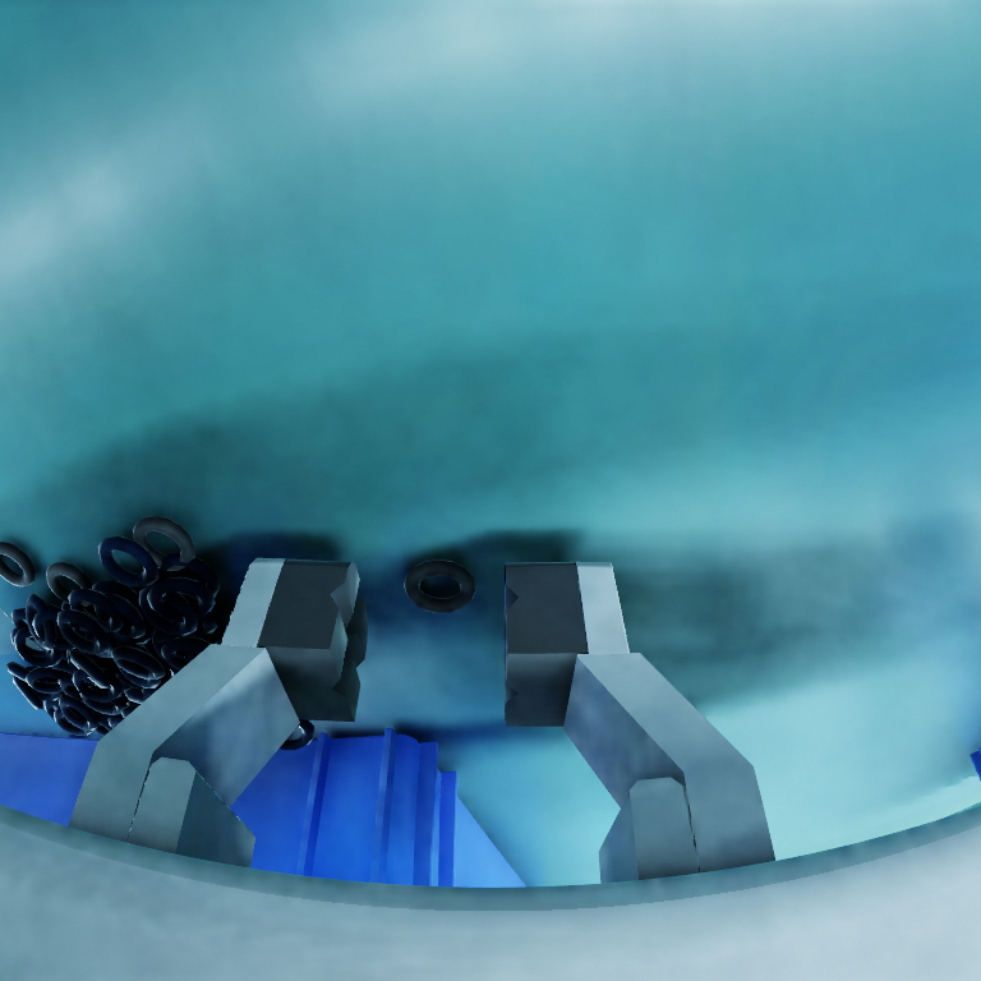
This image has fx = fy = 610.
The lateral offset of the spot at pixel (967, 32) from the gripper fingertips is 7 cm to the right.
Straight-line range from the fingertips to the spot at pixel (226, 507): 3 cm.
Straight-line range from the fingertips to the spot at pixel (454, 694): 4 cm.
